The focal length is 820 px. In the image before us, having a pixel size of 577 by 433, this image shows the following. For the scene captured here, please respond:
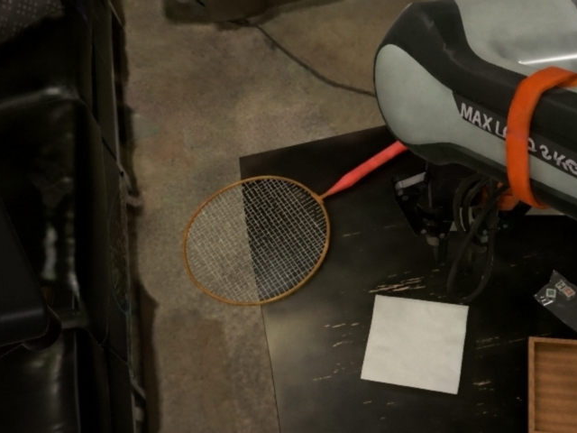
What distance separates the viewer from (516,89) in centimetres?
40.7

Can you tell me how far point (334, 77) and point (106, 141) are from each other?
67.7cm

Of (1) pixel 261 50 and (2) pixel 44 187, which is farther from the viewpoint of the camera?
(1) pixel 261 50

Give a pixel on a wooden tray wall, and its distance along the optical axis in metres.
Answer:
[563,344], 1.364 metres

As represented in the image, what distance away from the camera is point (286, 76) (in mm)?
2354

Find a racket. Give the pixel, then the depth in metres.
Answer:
(384, 157), 1.631 metres

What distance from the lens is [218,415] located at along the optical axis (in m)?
1.82

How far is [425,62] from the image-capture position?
1.526 feet

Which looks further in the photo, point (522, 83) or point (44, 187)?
point (44, 187)

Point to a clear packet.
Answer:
(575,315)

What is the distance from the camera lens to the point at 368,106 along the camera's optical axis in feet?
7.36

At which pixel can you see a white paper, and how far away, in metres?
(429, 354), 1.415 metres

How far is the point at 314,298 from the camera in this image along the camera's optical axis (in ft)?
4.97

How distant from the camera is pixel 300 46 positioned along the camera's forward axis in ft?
7.91

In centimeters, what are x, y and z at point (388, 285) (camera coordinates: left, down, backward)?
(-18.3, 12.7, -150.3)

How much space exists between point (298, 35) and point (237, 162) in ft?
1.61

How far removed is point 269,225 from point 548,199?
122.0 centimetres

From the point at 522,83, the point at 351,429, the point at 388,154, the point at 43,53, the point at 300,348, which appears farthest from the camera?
the point at 43,53

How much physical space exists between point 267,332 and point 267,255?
163 mm

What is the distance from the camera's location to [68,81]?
75.81 inches

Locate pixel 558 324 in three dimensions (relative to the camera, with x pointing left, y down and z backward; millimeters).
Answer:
(-465, 186, -1408)
